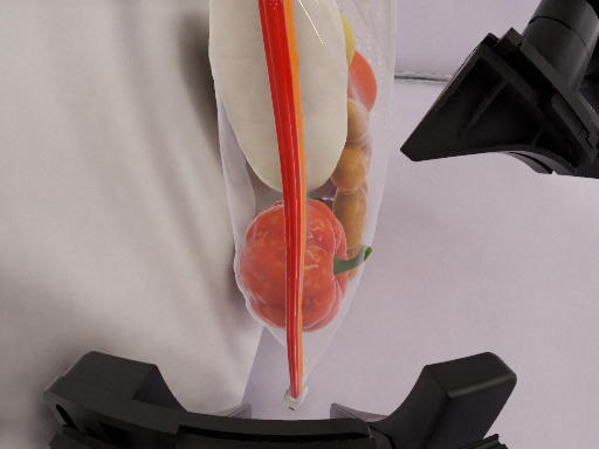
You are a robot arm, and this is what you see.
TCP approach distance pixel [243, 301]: 39 mm
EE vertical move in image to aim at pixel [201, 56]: up
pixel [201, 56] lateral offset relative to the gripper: left by 37 mm
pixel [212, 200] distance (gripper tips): 122 mm
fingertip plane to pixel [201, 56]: 5 mm
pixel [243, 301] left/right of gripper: left
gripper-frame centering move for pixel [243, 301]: left by 28 mm / up by 53 mm
